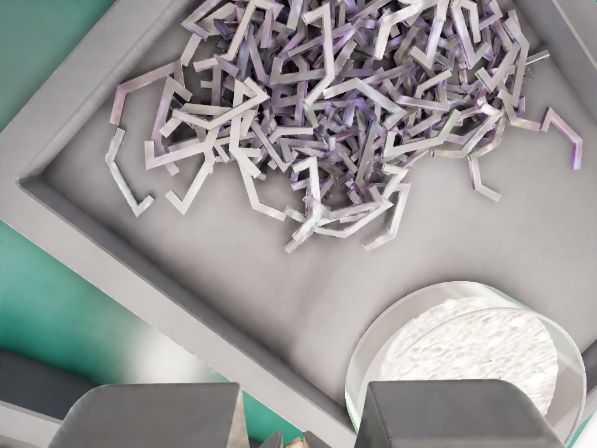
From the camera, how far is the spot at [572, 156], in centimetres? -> Approximately 19.6 centimetres.
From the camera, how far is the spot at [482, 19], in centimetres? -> Approximately 16.3 centimetres.
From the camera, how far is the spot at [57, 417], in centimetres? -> Approximately 16.6 centimetres.
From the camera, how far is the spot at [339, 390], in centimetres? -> Approximately 20.6 centimetres.
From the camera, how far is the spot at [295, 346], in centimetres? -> Approximately 19.6 centimetres.
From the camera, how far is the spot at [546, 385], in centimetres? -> Approximately 20.7 centimetres.
